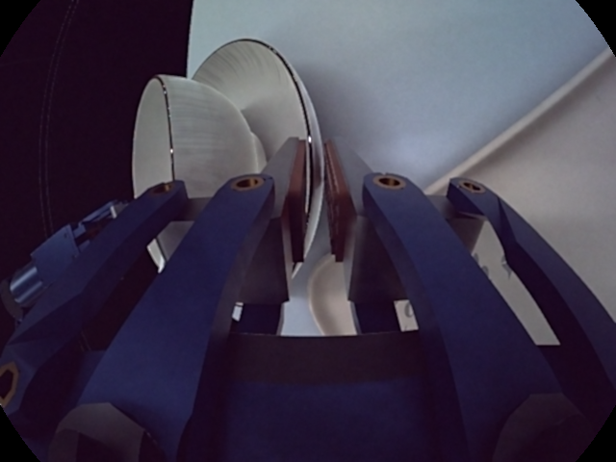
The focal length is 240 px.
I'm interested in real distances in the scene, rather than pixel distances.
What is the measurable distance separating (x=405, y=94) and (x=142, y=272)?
139.1 centimetres

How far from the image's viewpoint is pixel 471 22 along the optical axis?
0.227 feet

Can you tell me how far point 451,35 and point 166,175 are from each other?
211 mm

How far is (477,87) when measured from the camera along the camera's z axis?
0.264 ft

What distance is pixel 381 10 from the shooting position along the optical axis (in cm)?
9.6

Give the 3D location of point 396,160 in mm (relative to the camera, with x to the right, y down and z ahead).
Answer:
(46, -37, 118)

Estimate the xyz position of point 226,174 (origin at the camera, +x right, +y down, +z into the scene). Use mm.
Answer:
(-34, -24, 96)

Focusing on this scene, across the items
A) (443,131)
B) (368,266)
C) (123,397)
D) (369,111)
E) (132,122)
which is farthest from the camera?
(132,122)

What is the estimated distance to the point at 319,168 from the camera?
0.312 feet

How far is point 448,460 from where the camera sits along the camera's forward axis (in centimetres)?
1.0

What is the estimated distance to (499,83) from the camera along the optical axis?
0.239 ft

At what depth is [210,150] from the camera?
0.288ft

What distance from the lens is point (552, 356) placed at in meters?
0.015

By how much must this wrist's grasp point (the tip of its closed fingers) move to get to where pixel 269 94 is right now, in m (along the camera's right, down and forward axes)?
(-0.027, -0.057, 0.036)

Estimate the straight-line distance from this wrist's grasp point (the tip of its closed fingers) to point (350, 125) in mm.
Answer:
51

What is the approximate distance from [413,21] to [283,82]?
0.082 meters

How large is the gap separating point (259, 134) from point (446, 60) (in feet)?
0.393

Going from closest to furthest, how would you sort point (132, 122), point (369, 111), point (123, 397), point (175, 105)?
1. point (123, 397)
2. point (175, 105)
3. point (369, 111)
4. point (132, 122)

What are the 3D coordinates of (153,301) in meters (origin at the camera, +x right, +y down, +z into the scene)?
(-0.015, 0.007, 0.019)

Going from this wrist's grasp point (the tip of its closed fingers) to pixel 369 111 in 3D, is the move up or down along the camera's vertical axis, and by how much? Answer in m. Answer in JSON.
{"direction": "up", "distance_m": 0.038}

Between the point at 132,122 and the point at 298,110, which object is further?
the point at 132,122

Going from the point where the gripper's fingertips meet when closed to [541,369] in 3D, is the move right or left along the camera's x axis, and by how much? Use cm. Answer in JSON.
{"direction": "right", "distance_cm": 1.6}

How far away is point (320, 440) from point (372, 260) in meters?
0.035

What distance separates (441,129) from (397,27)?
0.213 feet

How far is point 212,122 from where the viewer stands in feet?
0.292

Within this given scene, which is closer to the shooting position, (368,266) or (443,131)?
(368,266)

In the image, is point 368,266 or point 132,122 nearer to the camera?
point 368,266
